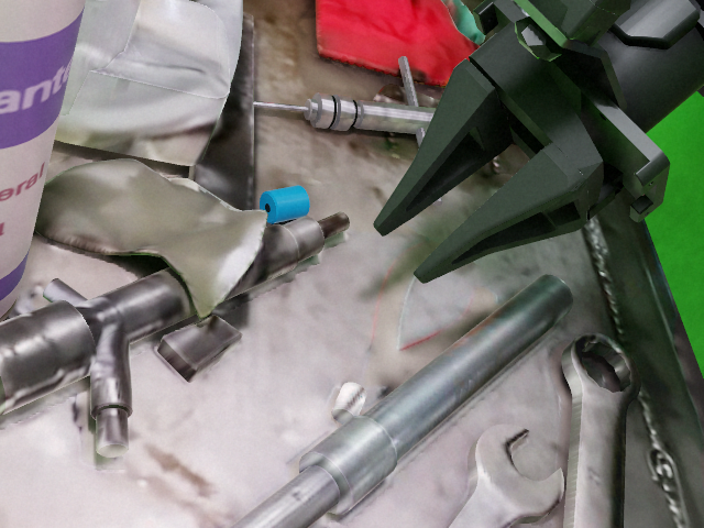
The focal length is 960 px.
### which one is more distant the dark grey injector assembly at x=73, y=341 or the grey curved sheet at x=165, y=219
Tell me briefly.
The grey curved sheet is more distant.

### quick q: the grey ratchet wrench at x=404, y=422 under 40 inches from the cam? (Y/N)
Y

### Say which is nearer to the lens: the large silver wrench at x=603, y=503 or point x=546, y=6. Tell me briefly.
Point x=546, y=6 is nearer.

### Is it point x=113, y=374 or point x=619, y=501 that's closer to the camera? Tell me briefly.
Point x=113, y=374 is closest.

